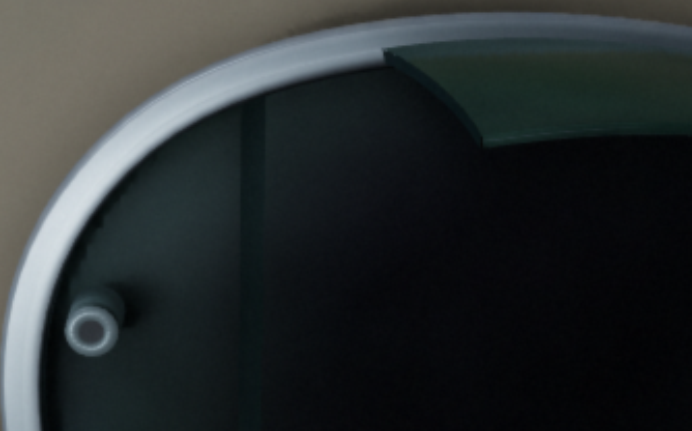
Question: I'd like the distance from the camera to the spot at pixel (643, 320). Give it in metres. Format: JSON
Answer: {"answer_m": 0.164}

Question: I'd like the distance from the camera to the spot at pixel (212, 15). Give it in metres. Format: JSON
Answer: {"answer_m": 0.165}

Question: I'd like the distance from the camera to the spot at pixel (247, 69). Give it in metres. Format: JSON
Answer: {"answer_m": 0.137}

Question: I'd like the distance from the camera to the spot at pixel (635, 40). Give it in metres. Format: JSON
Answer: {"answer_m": 0.149}

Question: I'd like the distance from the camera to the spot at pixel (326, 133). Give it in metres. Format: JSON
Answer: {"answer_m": 0.143}

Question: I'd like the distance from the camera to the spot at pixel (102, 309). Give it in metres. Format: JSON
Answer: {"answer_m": 0.135}

